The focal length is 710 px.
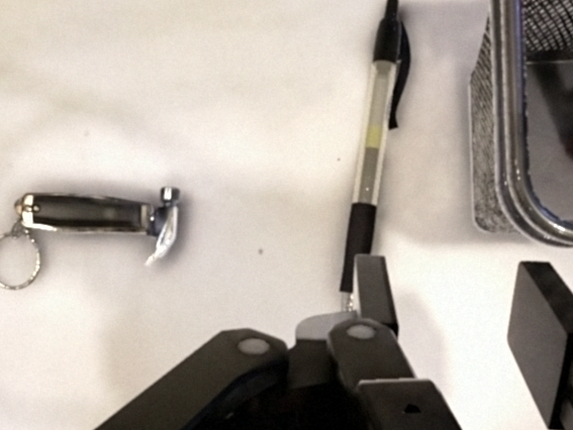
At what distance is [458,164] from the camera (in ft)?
1.02

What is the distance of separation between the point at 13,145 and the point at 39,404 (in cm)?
11.5

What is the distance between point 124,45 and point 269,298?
5.04 inches

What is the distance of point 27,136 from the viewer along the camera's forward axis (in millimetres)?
323

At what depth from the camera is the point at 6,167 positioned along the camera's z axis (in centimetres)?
32.2

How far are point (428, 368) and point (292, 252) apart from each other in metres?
0.08

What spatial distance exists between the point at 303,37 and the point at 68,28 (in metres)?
0.10

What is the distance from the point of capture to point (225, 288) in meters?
0.31

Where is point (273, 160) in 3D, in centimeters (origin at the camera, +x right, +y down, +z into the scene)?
(-0.6, -2.2, 31.5)

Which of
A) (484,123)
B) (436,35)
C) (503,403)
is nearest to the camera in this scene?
(484,123)

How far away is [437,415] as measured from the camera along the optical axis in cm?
9.0

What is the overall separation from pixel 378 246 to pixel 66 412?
0.15 m

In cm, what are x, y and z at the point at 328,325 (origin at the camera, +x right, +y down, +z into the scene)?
(0.8, 2.1, 13.5)

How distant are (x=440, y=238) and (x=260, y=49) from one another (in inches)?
4.46

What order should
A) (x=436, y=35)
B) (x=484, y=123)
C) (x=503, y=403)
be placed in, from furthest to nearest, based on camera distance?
1. (x=436, y=35)
2. (x=503, y=403)
3. (x=484, y=123)

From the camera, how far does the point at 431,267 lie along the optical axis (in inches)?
12.01

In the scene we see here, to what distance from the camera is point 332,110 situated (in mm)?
316

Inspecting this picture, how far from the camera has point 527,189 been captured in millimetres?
183

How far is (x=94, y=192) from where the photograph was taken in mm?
318

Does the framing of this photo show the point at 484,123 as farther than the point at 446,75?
No

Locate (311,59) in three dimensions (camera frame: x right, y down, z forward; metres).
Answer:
(0.011, -0.066, 0.320)
